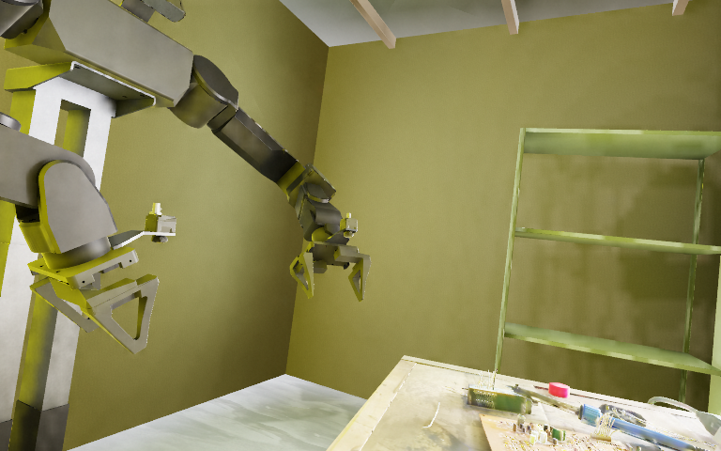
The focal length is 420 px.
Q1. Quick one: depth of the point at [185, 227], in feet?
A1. 6.9

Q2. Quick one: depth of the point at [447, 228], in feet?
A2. 8.4

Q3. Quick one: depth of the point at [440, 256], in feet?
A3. 8.4

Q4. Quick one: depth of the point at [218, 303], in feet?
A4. 7.7

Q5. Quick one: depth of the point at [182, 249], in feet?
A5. 6.9

